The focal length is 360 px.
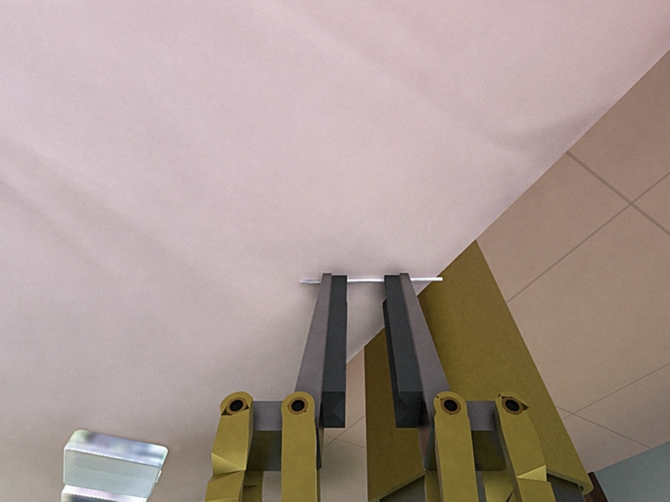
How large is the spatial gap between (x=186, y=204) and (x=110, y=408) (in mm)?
193

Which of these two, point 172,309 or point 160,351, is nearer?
point 172,309

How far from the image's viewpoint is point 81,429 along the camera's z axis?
0.28 m

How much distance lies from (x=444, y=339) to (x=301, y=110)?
0.30m

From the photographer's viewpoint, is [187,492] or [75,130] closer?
[75,130]

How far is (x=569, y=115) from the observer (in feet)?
0.41

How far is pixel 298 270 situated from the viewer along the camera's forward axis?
0.577 ft

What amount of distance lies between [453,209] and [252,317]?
4.73 inches

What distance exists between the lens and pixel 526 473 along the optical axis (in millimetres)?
87

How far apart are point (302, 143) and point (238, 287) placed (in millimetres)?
84

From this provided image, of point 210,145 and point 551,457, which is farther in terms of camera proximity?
point 551,457

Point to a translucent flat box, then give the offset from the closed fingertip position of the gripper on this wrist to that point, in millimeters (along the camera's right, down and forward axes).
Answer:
(100, 453), offset (-188, 129, 94)

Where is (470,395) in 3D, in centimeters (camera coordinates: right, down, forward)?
(12.1, 12.8, 31.0)

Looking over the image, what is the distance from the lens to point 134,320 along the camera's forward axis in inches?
7.99

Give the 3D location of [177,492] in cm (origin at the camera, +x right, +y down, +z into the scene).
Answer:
(-15.1, 23.3, 35.0)

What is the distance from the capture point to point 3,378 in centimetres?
24.2

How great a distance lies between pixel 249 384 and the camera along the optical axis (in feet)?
0.78

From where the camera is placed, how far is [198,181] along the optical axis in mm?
149
